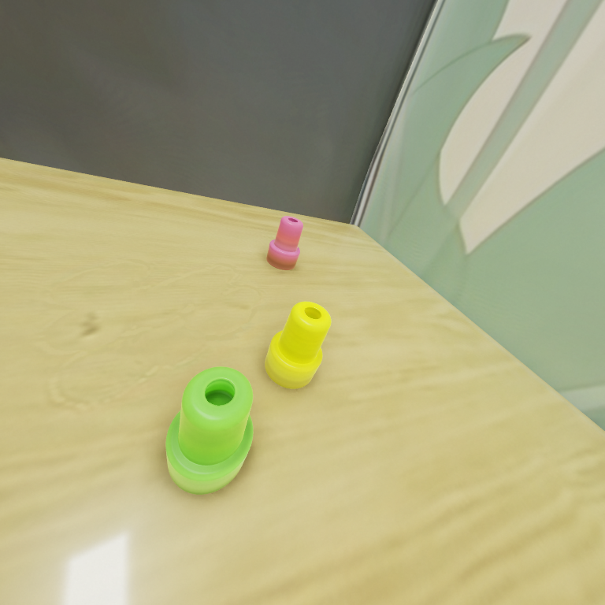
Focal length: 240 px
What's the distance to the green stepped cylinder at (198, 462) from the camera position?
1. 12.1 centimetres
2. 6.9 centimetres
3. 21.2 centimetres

2

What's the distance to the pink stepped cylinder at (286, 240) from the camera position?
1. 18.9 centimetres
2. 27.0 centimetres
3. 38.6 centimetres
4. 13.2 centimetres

1

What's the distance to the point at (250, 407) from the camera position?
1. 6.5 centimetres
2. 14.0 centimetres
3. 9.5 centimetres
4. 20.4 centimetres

1

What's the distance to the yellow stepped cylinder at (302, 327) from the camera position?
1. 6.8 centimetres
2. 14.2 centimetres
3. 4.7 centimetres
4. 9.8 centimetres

4

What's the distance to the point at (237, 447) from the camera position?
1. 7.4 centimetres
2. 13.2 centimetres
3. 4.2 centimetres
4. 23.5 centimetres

1

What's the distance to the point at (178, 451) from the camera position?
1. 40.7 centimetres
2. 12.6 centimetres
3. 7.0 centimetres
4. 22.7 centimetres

3

